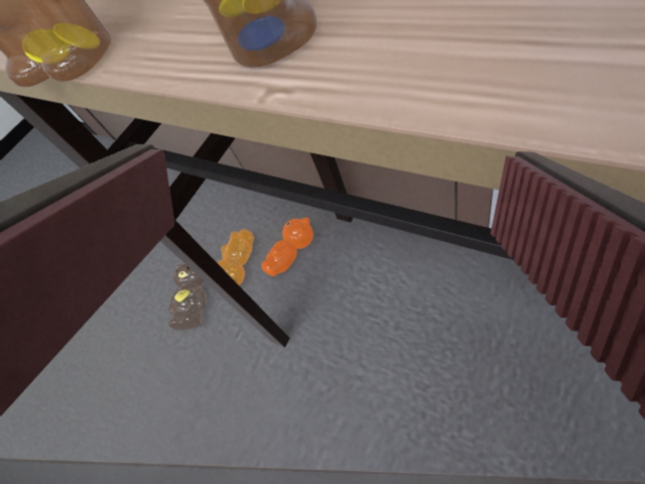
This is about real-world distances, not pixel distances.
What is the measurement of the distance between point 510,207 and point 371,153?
0.10 m

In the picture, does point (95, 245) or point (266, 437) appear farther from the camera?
point (266, 437)

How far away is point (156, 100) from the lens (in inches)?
9.79

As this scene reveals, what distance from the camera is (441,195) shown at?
0.90 meters

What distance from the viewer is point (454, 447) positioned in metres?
0.76

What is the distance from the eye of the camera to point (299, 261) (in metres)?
1.06

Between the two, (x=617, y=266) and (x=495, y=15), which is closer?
(x=617, y=266)

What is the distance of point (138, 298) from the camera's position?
1134 millimetres

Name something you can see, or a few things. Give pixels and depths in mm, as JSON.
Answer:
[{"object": "brown bear bank", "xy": [181, 301], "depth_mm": 1007}, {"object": "orange toy", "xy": [293, 235], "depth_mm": 1017}]

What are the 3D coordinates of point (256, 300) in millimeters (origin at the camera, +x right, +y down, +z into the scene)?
(-163, 146, 1032)

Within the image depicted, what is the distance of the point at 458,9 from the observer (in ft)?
0.68

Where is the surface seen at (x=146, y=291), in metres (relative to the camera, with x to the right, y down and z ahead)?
(-0.481, 0.136, 1.140)

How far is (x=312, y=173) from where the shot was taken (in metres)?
1.08

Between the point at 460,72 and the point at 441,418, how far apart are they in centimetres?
74.8

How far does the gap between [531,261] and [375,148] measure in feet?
0.37

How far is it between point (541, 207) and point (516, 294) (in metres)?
0.87

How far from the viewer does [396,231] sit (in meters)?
1.03

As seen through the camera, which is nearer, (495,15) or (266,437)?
(495,15)
